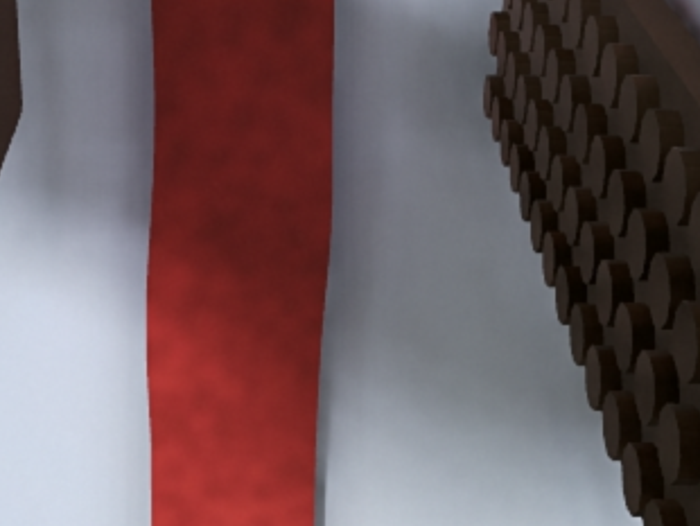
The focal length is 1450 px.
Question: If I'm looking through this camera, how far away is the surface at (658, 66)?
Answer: Approximately 6.5 cm.

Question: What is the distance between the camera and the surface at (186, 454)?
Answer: Approximately 15.1 cm.

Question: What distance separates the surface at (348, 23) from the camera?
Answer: Approximately 13.4 cm.

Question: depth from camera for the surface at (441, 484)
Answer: Approximately 16.0 cm.

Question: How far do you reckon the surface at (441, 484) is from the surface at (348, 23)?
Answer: Approximately 5.3 cm.

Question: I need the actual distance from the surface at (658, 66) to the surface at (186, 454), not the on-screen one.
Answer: Approximately 9.5 cm.

